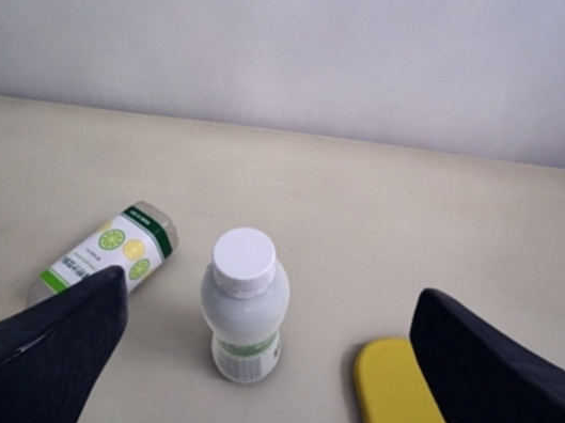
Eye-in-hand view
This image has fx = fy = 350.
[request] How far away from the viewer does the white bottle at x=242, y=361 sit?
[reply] 0.285 metres
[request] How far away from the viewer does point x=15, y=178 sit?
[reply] 0.470 metres
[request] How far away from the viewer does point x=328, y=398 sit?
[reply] 0.321 metres
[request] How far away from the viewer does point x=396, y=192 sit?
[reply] 0.501 metres
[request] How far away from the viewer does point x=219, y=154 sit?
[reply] 0.530 metres
